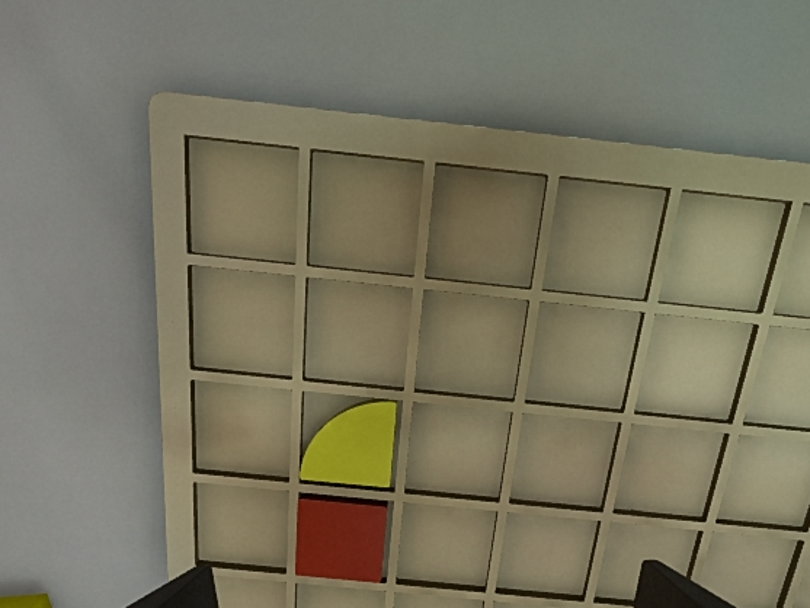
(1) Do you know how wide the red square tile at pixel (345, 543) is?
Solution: 25 millimetres
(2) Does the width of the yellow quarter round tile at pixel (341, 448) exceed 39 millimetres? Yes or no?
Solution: no
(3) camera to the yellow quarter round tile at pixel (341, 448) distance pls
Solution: 137 millimetres
